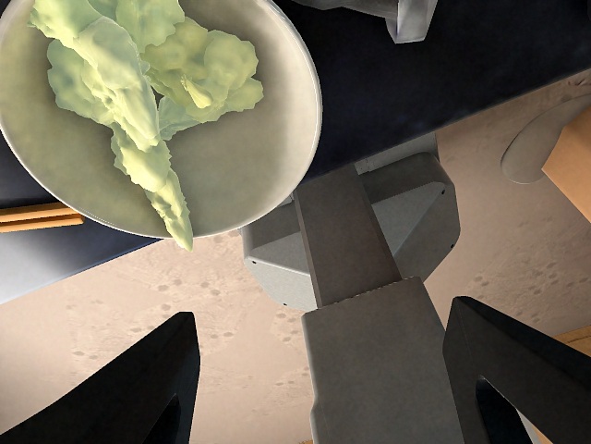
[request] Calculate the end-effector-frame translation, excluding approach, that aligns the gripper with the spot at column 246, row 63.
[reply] left 2.8 centimetres / up 3.3 centimetres
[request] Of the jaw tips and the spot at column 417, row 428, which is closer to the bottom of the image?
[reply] the spot at column 417, row 428
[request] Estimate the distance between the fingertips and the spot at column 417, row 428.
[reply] about 38.9 centimetres
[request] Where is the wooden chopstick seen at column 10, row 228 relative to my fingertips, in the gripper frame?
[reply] left 18.5 centimetres / down 6.8 centimetres / forward 16.7 centimetres
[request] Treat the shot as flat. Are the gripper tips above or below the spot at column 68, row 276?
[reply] below
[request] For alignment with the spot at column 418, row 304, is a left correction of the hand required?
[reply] no
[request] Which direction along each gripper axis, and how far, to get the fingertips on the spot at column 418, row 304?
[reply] right 14.2 centimetres / down 25.9 centimetres / forward 32.7 centimetres
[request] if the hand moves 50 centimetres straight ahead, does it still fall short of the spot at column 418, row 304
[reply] no
